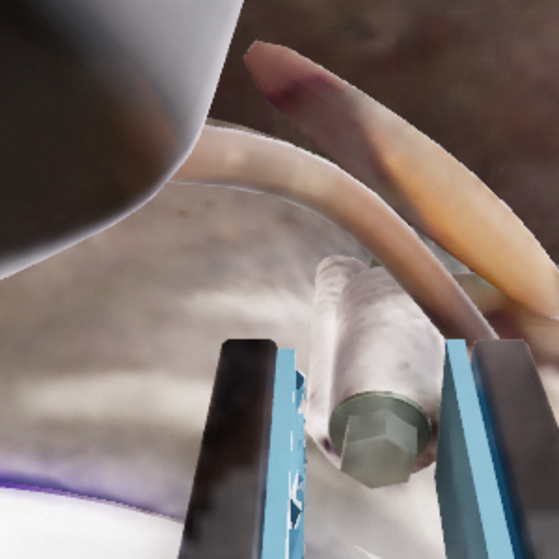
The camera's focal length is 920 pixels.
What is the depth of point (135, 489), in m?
0.099
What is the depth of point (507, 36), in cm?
16.4
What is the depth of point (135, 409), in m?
0.107
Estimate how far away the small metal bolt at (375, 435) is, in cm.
10.3
